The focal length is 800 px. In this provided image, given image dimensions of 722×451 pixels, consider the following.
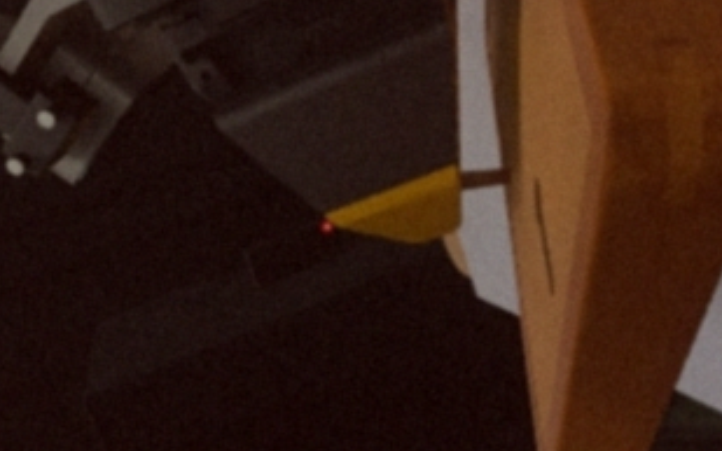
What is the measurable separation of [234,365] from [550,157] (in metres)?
1.479

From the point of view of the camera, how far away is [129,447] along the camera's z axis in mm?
1534

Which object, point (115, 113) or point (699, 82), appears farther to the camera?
point (115, 113)

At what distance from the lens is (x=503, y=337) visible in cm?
146.2

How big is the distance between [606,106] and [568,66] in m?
0.026

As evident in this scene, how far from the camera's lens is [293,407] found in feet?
4.437

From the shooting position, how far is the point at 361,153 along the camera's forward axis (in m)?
0.190

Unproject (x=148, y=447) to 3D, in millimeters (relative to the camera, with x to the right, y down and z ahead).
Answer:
(-404, 424, 1543)

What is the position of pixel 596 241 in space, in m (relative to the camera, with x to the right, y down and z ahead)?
(0.032, 0.002, 0.106)

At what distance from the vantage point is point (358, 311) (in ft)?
5.310

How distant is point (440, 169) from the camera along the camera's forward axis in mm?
189

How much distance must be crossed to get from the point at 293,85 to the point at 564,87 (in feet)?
0.258

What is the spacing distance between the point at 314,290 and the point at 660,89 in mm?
1605

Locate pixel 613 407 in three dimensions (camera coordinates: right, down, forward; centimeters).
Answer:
(4.6, 3.3, 14.3)

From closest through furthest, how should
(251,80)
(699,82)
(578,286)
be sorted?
(699,82) → (578,286) → (251,80)

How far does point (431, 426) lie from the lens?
4.761 feet

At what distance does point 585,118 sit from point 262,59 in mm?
106

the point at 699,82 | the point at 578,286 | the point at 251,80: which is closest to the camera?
the point at 699,82

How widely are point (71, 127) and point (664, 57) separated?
0.151 meters

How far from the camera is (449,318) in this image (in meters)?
1.673

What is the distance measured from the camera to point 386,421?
4.645ft
